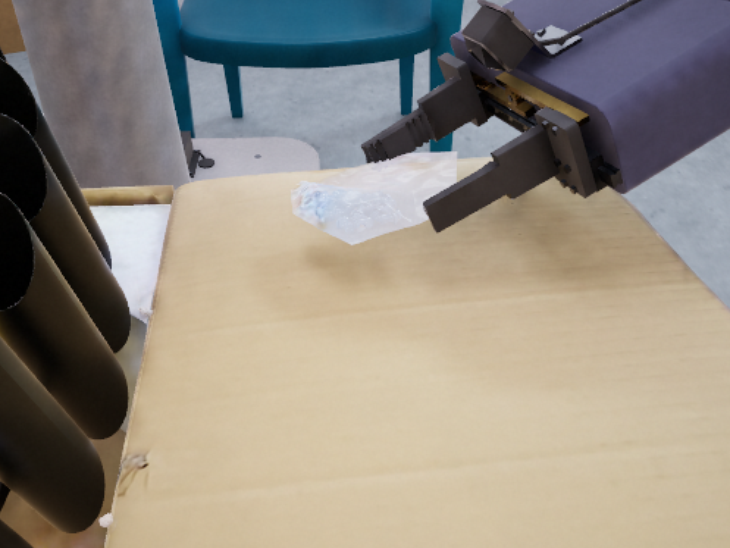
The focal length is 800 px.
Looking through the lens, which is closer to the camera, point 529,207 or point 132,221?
point 529,207

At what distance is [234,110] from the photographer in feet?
6.74

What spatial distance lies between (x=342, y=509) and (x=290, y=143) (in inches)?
46.60

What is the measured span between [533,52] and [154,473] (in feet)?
0.85

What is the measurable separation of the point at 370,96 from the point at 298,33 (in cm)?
75.4

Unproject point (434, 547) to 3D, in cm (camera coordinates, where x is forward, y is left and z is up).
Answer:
(25.3, -2.2, -8.6)

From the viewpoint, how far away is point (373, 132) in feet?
6.63

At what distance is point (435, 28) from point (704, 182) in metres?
0.80

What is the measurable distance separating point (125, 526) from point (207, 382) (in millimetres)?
74

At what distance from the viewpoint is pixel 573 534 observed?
255 mm

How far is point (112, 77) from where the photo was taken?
3.204 ft

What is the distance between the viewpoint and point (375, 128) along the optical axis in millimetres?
2036

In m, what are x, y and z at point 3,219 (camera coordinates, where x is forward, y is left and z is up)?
(0.297, 0.135, 0.020)

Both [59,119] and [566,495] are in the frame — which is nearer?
[566,495]

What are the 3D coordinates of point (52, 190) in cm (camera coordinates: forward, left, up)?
(32.2, 12.6, 3.4)

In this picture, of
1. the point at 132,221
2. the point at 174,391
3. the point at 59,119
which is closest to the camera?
the point at 174,391

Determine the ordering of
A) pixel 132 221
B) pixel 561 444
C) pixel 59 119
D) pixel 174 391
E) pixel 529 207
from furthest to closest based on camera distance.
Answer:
pixel 59 119, pixel 132 221, pixel 529 207, pixel 174 391, pixel 561 444

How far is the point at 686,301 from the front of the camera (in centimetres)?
36.3

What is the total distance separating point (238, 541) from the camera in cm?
25.7

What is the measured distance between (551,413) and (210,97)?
2.00 meters

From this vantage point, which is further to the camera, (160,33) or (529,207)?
(160,33)

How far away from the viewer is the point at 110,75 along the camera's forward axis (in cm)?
97.5

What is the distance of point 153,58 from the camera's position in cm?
101.3
